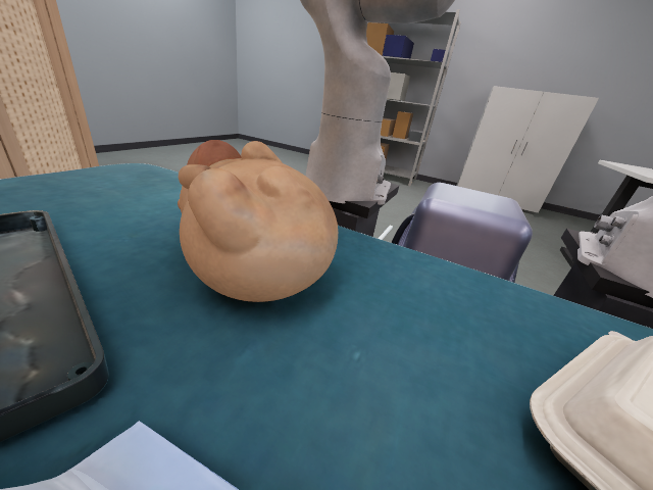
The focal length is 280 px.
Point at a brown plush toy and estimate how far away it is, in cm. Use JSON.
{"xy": [234, 207], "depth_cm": 18.7}
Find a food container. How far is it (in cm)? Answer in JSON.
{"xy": [591, 487], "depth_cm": 16.1}
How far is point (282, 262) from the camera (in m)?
0.21
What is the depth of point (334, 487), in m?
0.15
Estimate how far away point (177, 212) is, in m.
0.41
